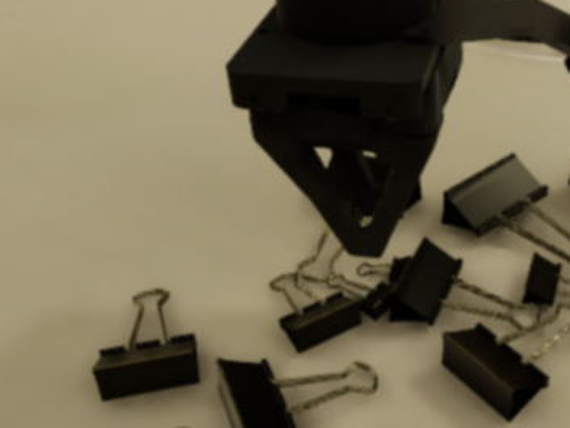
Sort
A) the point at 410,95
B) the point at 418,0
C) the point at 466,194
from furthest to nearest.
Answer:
the point at 466,194 > the point at 418,0 > the point at 410,95

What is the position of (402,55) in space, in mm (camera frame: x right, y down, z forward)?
(38, -51, 268)

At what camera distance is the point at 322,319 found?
1.180 ft

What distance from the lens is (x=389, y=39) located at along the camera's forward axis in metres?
0.277

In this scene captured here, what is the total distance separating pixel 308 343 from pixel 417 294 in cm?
5.2

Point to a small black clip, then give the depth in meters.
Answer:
(380,298), 0.373 meters

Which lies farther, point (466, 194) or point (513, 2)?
point (466, 194)

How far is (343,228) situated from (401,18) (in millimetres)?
96

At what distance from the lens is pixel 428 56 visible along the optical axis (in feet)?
0.871

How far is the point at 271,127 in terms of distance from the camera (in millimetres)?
297

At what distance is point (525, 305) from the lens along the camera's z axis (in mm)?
363

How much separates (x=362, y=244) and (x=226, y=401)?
0.083 meters

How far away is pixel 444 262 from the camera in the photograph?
38.3 centimetres

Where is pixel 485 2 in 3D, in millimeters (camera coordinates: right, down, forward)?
(71, -75, 288)

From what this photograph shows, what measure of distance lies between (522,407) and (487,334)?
36 millimetres

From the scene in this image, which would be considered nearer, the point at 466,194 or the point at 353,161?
the point at 353,161

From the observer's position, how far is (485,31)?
0.884 feet

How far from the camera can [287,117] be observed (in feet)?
0.962
